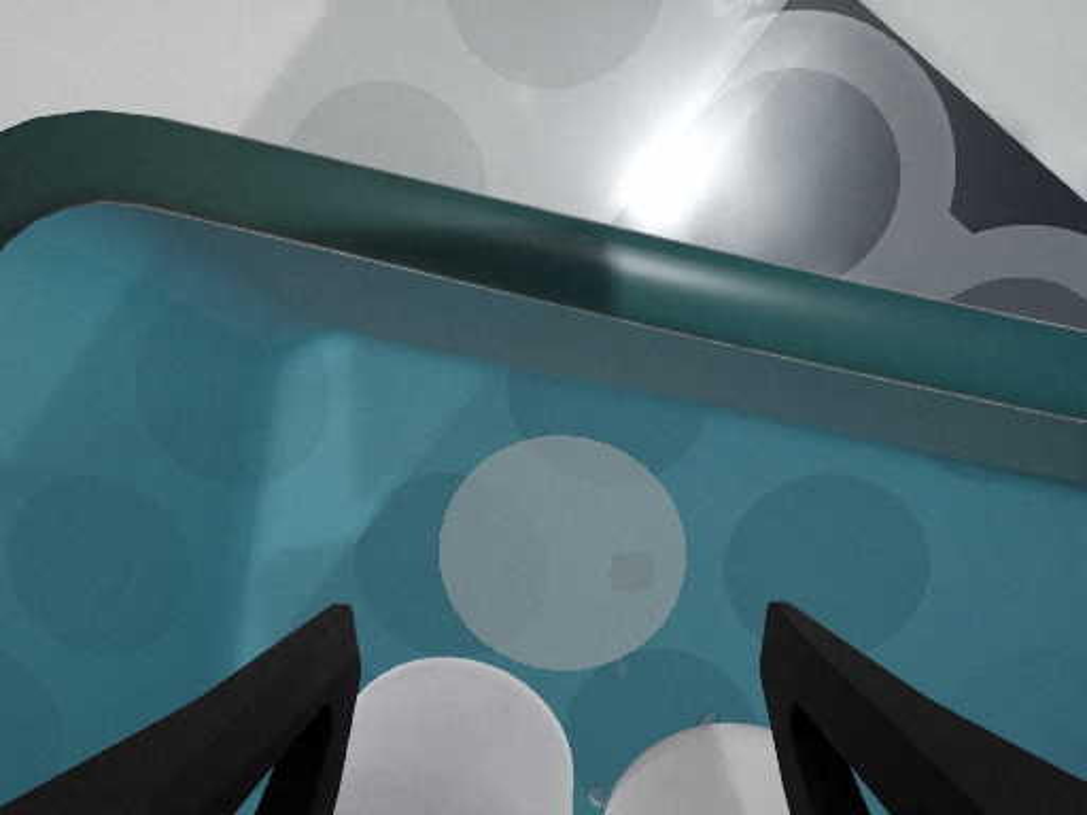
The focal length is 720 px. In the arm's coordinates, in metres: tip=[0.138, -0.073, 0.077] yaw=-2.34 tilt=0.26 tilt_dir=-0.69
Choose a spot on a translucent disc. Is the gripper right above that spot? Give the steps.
Translucent disc: pixel (516, 571)
Where the gripper would land: (564, 503)
Error right in the picture ≈ -0.012 m
Error up in the picture ≈ -0.017 m
Picture right, in the arm's axes = (cos(yaw), sin(yaw)) = (cos(-2.34), sin(-2.34)) = (-0.696, -0.718)
Picture up, in the arm's axes = (-sin(yaw), cos(yaw)) = (0.718, -0.696)
Move = error right * picture right + error up * picture up = -0.012 * (-0.696, -0.718) + (-0.017) * (0.718, -0.696) = (-0.004, 0.020) m
Goal = tip + move = (0.138, -0.073) + (-0.004, 0.020) = (0.134, -0.053) m
Length of the move = sqrt((-0.004)^2 + 0.020^2) = 0.02040 m
Lined up (within 0.02 m)? 0.02040 >= 0.02, so no
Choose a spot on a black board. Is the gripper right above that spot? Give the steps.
Black board: pixel (984, 158)
Where the gripper would land: (564, 503)
Error right in the picture ≈ 0.097 m
Error up in the picture ≈ 0.080 m
Picture right, in the arm's axes = (cos(yaw), sin(yaw)) = (cos(-2.34), sin(-2.34)) = (-0.696, -0.718)
Picture up, in the arm's axes = (-sin(yaw), cos(yaw)) = (0.718, -0.696)
Move = error right * picture right + error up * picture up = 0.097 * (-0.696, -0.718) + 0.080 * (0.718, -0.696) = (-0.010, -0.125) m
Goal = tip + move = (0.138, -0.073) + (-0.010, -0.125) = (0.128, -0.198) m
Length of the move = sqrt((-0.010)^2 + (-0.125)^2) = 0.125 m
Lined up (within 0.02 m)? 0.125 >= 0.02, so no
